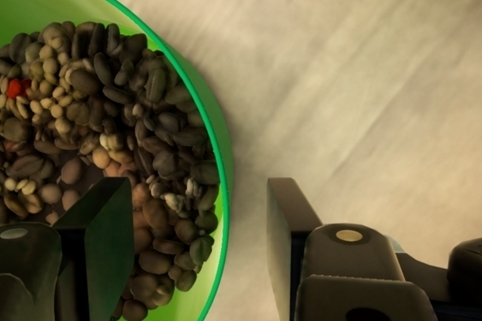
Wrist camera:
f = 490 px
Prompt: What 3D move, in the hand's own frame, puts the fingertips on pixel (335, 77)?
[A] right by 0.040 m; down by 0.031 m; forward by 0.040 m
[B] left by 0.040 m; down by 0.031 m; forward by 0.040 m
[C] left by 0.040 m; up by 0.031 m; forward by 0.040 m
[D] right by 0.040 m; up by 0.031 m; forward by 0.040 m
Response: [D]

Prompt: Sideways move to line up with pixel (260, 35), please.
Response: Right by 0.017 m

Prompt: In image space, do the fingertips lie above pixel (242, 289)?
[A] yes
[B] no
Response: [A]

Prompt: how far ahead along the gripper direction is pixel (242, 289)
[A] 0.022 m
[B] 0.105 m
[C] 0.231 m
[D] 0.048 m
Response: [D]

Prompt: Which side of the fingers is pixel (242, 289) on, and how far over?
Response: Right by 0.012 m

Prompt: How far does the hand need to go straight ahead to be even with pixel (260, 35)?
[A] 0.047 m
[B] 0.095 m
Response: [A]

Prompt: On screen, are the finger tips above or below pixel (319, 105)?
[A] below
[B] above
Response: [A]

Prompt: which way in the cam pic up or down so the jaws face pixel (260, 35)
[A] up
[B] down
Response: [A]

